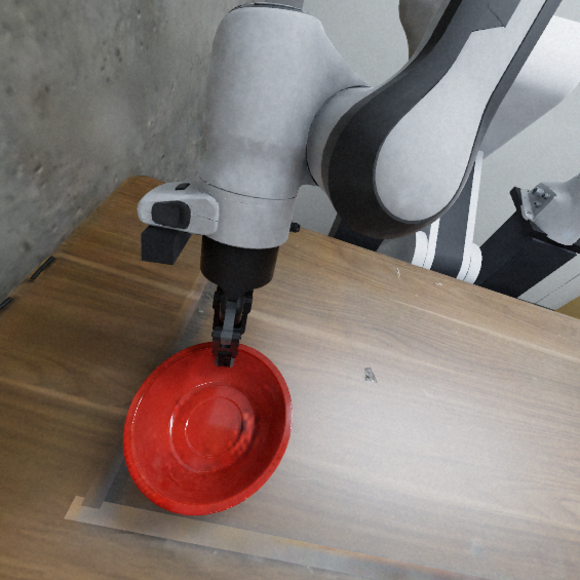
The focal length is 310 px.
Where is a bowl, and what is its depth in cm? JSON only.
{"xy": [219, 447], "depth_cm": 35.1}
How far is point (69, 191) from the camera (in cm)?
45.7
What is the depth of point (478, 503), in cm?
40.8
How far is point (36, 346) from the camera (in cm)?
37.9
